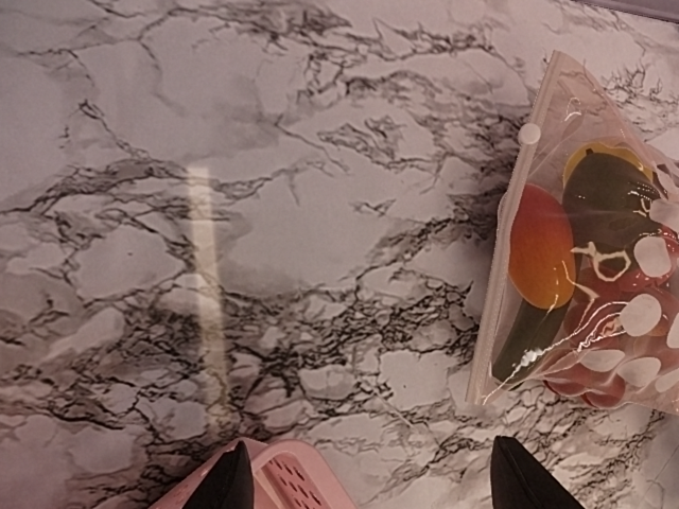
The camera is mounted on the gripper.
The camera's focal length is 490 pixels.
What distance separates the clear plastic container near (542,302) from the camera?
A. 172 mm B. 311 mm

B.

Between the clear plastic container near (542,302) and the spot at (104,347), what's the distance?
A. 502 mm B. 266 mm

B.

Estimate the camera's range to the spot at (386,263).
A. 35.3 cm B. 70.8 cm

A.

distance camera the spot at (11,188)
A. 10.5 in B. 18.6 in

A.

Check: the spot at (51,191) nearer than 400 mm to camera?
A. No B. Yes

B.

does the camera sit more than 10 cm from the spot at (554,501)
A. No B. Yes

A.

